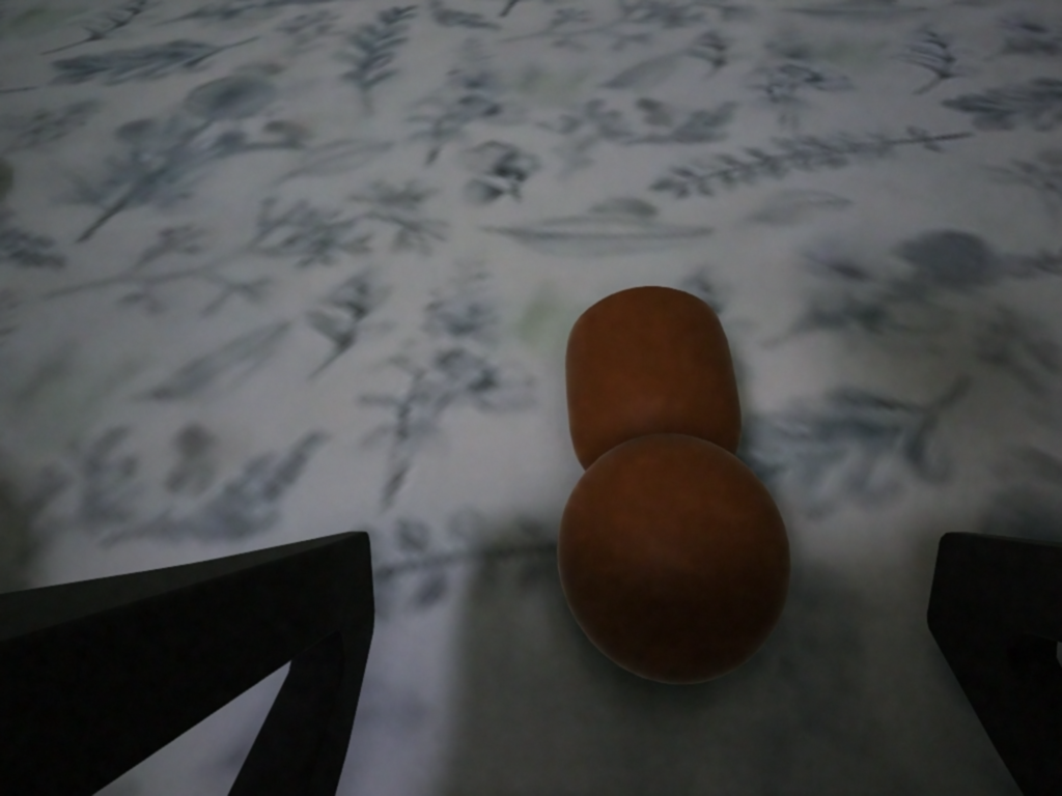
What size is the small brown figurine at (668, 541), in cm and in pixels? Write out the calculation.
Actual size ≈ 6.6 cm
Edge pixels: (595, 303), (711, 679)
Size in pixels = √((711 − 595)² + (679 − 303)²) = 393 px
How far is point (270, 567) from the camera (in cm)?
5.7
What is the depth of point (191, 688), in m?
0.04
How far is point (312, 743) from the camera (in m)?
0.07
